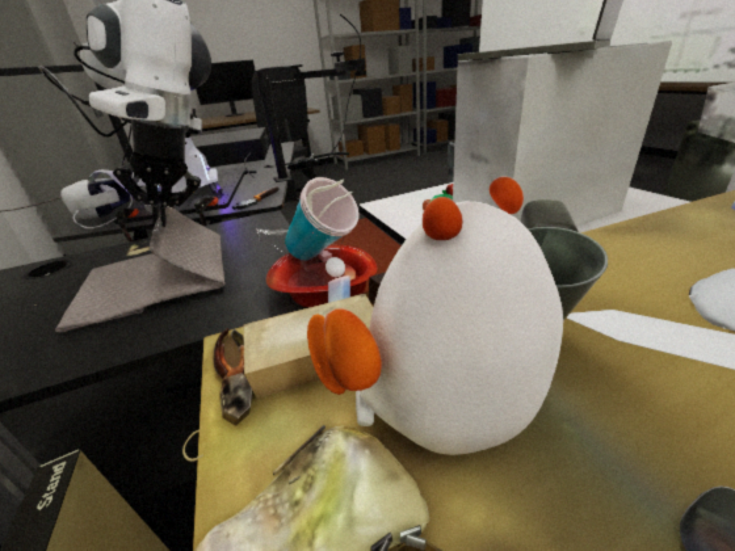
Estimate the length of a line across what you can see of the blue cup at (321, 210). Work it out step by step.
Actual span ≈ 11.5 cm
Edges: (288, 227), (352, 196)
Span in pixels = √((352 − 288)² + (227 − 196)²) = 71 px
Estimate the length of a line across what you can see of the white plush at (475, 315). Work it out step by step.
Actual span ≈ 20.1 cm
Edges: (362, 426), (541, 252)
Span in pixels = √((541 − 362)² + (426 − 252)²) = 250 px
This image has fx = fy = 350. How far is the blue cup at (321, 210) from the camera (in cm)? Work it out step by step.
Depth = focal length × actual span / span in pixels = 350 × 11.5 / 71 = 56.7 cm
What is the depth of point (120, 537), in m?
0.482
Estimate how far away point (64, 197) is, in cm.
97.7
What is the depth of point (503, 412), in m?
0.257
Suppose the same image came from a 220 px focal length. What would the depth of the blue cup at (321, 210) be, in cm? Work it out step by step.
Depth = focal length × actual span / span in pixels = 220 × 11.5 / 71 = 35.6 cm
